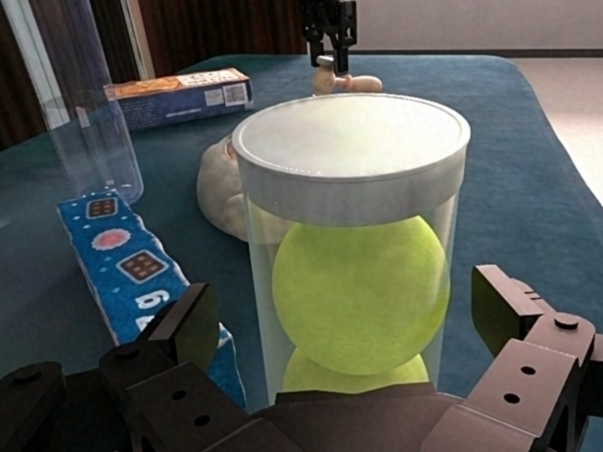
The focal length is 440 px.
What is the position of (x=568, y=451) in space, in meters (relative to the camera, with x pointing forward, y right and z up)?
(0.082, 0.051, -0.043)

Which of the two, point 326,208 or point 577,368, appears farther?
point 326,208

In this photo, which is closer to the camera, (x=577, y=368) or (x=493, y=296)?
(x=577, y=368)

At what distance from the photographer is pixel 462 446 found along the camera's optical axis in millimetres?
59

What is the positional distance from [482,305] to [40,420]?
0.377 feet

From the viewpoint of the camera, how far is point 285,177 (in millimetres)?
117

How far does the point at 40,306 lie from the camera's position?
0.341 meters

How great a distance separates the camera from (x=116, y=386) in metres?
0.095

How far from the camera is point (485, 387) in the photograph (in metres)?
0.074

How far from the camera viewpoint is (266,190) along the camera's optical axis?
0.125m

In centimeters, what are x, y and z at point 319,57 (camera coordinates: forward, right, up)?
(65.8, 2.9, 26.3)

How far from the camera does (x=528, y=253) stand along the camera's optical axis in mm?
331

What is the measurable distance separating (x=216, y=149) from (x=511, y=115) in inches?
16.70

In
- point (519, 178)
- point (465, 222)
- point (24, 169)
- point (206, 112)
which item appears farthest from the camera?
point (206, 112)

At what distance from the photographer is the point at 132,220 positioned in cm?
32.1

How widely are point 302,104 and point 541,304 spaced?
0.354 feet

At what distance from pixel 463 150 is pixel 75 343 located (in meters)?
0.280
